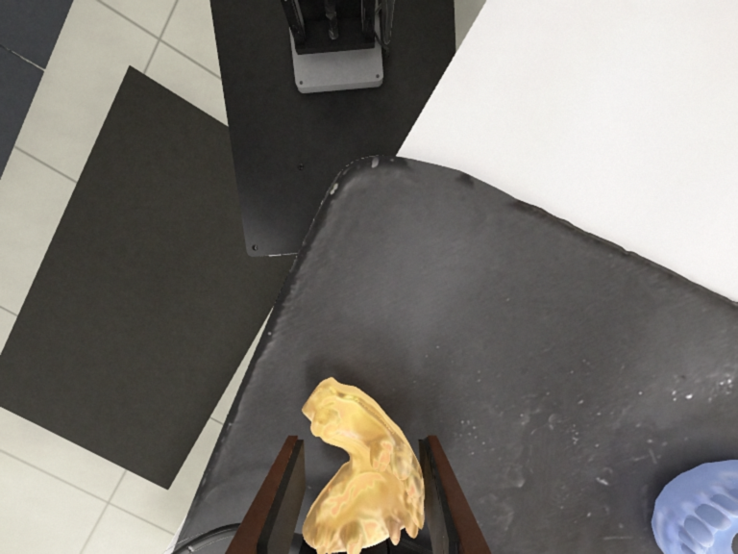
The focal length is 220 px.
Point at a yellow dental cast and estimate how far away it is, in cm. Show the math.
Pixel: (356, 503)
Edge pixels: (362, 391), (363, 548)
Apparent span = sqrt((363 - 362)**2 + (548 - 391)**2) = 157 px
Real span ~ 6.3 cm
Distance from the camera = focal length * real span / apparent span = 220 * 6.3 / 157 = 8.8 cm
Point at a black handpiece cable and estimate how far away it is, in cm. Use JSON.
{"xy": [227, 529], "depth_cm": 10.4}
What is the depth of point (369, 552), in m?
0.11
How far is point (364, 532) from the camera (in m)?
0.09
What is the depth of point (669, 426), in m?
0.12
